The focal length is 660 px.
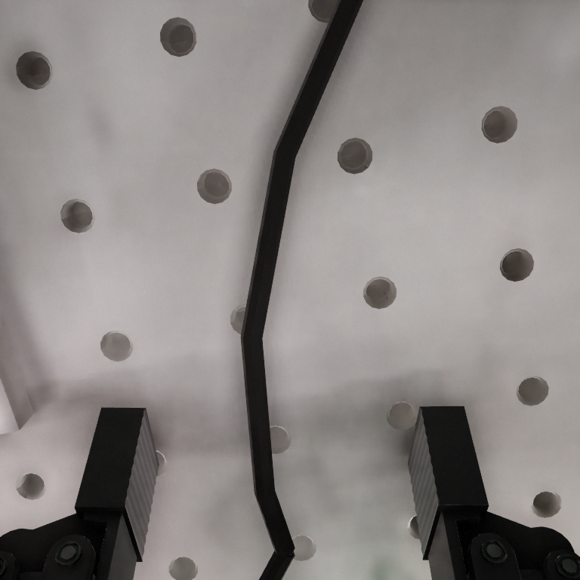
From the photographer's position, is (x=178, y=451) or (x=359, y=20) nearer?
(x=359, y=20)

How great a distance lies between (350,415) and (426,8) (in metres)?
0.07

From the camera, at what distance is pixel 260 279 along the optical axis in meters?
0.10

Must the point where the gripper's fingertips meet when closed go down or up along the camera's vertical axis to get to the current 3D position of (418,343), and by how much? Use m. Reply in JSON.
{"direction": "up", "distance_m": 0.018}

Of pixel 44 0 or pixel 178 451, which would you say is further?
pixel 178 451

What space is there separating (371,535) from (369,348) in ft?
0.13

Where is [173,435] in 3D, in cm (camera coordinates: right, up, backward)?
(-2.3, -2.9, -12.9)

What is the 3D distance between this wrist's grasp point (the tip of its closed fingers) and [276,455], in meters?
0.01

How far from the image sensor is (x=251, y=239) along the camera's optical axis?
118mm

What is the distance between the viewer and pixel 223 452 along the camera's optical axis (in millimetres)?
130

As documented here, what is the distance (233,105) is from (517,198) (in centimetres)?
5.2

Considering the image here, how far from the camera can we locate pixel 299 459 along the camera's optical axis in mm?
130

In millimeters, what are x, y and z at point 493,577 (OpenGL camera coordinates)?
(29, -41, -93)

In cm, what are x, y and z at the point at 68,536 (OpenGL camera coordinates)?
(-3.3, -3.7, -9.8)

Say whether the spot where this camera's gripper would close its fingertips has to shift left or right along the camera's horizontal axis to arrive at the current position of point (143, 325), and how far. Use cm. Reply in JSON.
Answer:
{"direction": "left", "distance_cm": 2.6}

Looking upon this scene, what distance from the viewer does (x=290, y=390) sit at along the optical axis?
12.6cm

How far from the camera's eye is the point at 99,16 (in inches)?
4.27

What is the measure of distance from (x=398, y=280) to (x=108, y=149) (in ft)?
0.18

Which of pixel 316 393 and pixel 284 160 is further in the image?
pixel 316 393

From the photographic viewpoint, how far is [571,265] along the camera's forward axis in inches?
4.69

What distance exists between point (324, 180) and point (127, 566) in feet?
0.24

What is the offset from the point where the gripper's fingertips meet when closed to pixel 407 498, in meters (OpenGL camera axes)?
(0.025, -0.014, -0.011)

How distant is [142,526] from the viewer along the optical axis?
0.373 feet

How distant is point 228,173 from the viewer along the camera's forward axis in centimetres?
11.5

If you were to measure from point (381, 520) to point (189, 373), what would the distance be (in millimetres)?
50
